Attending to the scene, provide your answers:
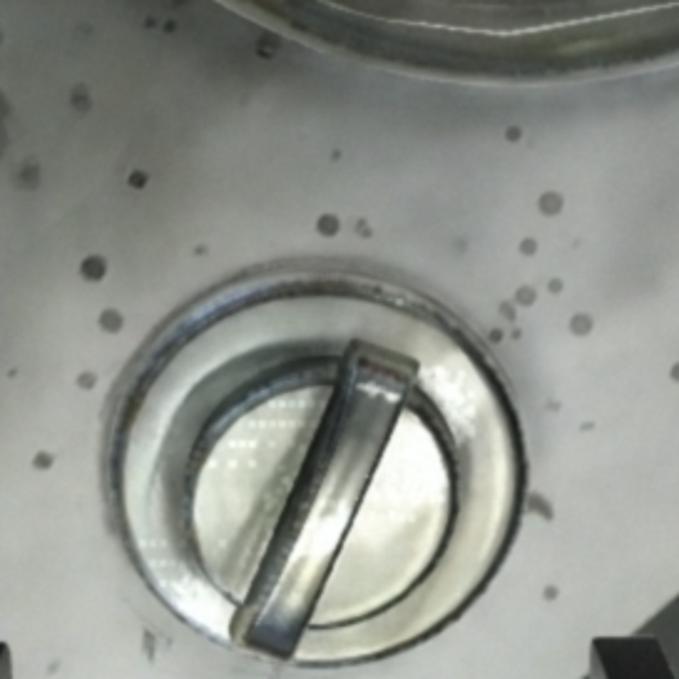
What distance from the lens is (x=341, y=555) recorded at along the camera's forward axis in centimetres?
23.0

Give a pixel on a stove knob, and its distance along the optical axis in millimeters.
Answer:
(346, 461), 219 millimeters

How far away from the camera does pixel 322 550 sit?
22.1 centimetres

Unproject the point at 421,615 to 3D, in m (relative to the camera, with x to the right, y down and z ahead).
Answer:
(0.011, 0.035, 0.240)

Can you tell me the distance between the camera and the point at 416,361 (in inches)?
8.88

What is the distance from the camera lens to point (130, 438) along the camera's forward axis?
23.3 centimetres

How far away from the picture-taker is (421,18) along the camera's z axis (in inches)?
8.29

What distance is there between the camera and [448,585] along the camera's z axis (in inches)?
9.40

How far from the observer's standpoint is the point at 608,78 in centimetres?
21.8

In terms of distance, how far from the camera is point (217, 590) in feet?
0.762
